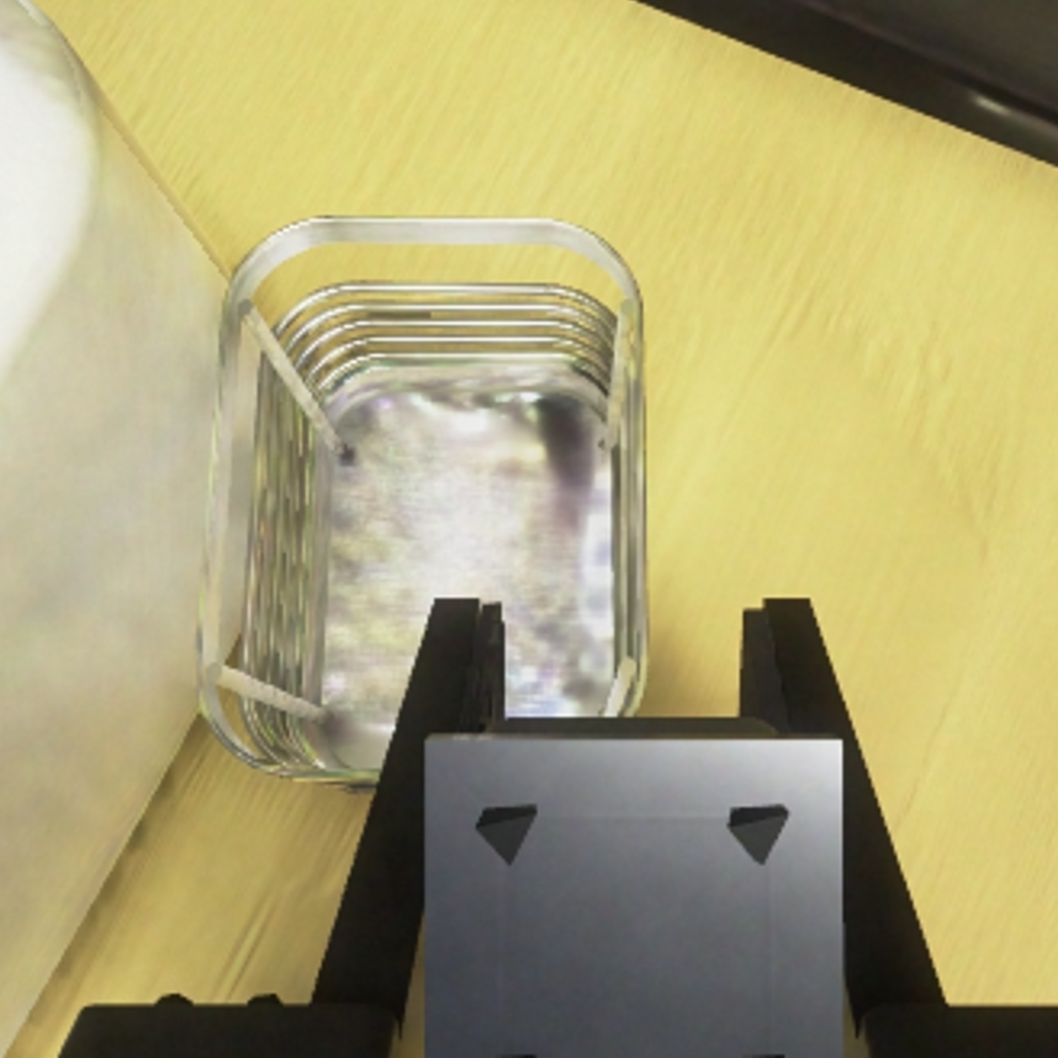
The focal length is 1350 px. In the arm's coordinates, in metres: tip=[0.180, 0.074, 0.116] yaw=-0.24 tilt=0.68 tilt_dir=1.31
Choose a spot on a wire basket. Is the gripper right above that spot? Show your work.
Wire basket: pixel (319, 619)
Spot straight below the gripper: (607, 743)
Offset right in the picture ≈ -0.069 m
Offset up in the picture ≈ 0.029 m
Picture right, in the arm's axes = (cos(yaw), sin(yaw)) = (cos(-0.24), sin(-0.24)) = (0.971, -0.238)
Picture up, in the arm's axes = (-sin(yaw), cos(yaw)) = (0.238, 0.971)
Move = offset right · picture right + offset up · picture up = -0.069 · (0.971, -0.238) + 0.029 · (0.238, 0.971) = (-0.060, 0.045) m
Goal = tip + move = (0.180, 0.074) + (-0.060, 0.045) = (0.120, 0.119) m
Length of the move = √((-0.060)² + 0.045²) = 0.075 m
Lined up (within 0.02 m)? 0.075 ≥ 0.02, so no
